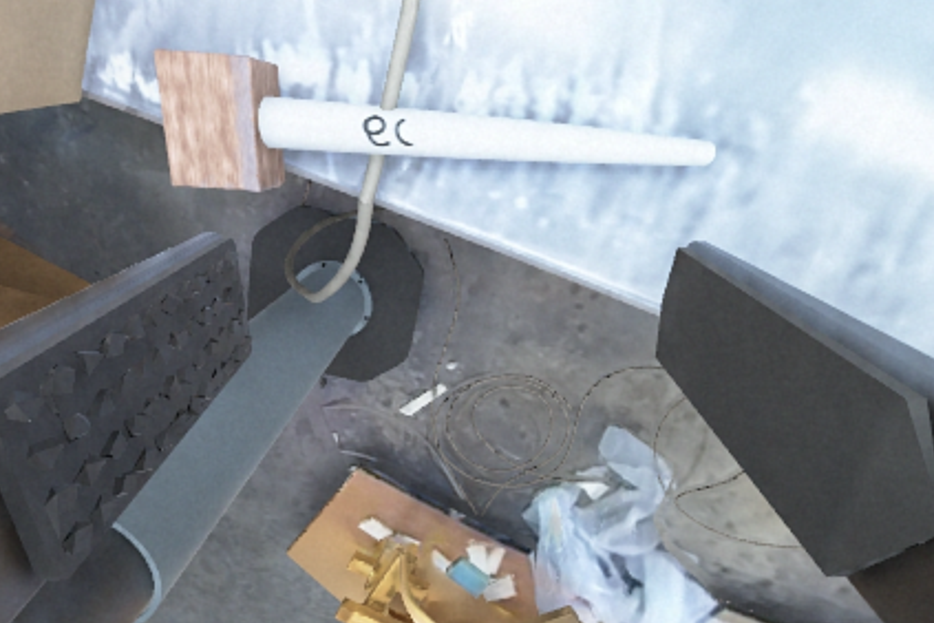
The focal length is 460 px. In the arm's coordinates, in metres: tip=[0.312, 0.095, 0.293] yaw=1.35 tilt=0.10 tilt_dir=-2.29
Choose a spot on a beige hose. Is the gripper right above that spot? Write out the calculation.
Beige hose: at (400, 49)
Spot straight below the gripper: (487, 170)
Gap right in the image ≈ -0.060 m
Gap up in the image ≈ 0.079 m
Image right, in the arm's axes = (cos(yaw), sin(yaw)) = (cos(1.35), sin(1.35)) = (0.219, 0.976)
Image up, in the arm's axes = (-sin(yaw), cos(yaw)) = (-0.976, 0.219)
Move = gap right × image right + gap up × image up = -0.060 × (0.219, 0.976) + 0.079 × (-0.976, 0.219) = (-0.090, -0.041) m
New position = tip + move = (0.312, 0.095) + (-0.090, -0.041) = (0.222, 0.054) m
Distance to move = √((-0.090)² + (-0.041)²) = 0.099 m
Lined up (within 0.02 m)? 0.099 ≥ 0.02, so no
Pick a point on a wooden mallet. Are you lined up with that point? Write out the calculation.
Wooden mallet: at (215, 140)
Spot straight below the gripper: (487, 170)
Gap right in the image ≈ -0.188 m
Gap up in the image ≈ 0.019 m
Image right, in the arm's axes = (cos(yaw), sin(yaw)) = (cos(1.35), sin(1.35)) = (0.219, 0.976)
Image up, in the arm's axes = (-sin(yaw), cos(yaw)) = (-0.976, 0.219)
Move = gap right × image right + gap up × image up = -0.188 × (0.219, 0.976) + 0.019 × (-0.976, 0.219) = (-0.060, -0.179) m
New position = tip + move = (0.312, 0.095) + (-0.060, -0.179) = (0.252, -0.084) m
Distance to move = √((-0.060)² + (-0.179)²) = 0.189 m
Lined up (within 0.02 m)? 0.189 ≥ 0.02, so no
